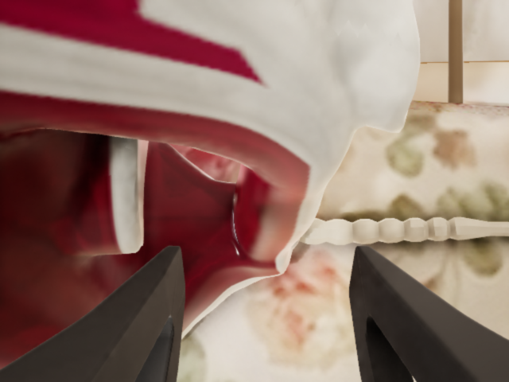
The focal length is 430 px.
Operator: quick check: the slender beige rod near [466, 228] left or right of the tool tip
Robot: Right
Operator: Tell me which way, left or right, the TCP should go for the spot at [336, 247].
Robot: Right
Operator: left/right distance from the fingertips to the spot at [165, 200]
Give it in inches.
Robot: Left by 1.6 in
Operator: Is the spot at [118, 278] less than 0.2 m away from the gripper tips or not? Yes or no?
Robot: Yes
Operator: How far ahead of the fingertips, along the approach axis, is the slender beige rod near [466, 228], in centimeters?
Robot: 7.3 cm
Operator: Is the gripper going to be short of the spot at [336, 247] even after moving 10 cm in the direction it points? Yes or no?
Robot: No
